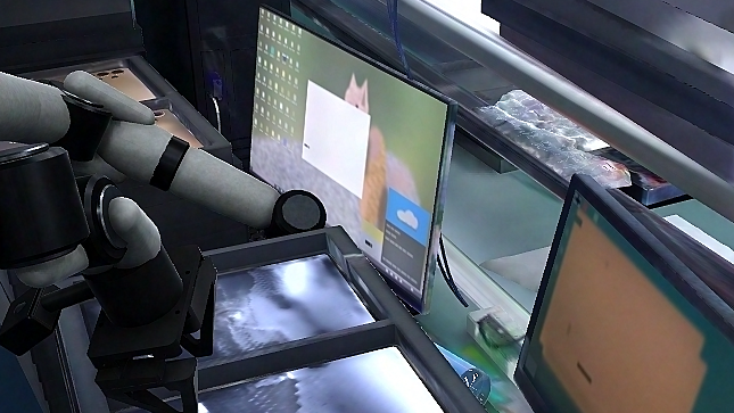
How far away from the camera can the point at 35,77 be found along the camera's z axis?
167.6cm

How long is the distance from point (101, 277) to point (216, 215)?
0.699 metres

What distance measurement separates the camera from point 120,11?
173.7 cm

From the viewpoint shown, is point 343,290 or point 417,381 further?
point 343,290

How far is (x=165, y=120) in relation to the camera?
152.3cm

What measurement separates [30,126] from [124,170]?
5.67 inches

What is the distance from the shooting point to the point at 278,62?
5.724ft

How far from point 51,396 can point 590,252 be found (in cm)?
72.0

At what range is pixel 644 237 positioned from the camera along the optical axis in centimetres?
112.3

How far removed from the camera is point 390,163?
1504 millimetres

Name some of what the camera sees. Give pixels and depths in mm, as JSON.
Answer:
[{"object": "dark grey tray", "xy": [561, 34], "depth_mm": 1022}]

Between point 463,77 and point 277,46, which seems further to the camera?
point 463,77

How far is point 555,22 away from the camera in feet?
3.366

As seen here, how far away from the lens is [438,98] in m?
1.391

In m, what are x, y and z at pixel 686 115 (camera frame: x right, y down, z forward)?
(0.264, -0.075, 0.878)

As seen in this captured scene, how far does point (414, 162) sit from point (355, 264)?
0.367m

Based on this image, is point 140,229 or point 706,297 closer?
point 140,229

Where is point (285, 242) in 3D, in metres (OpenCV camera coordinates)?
(-0.087, 0.039, 1.170)
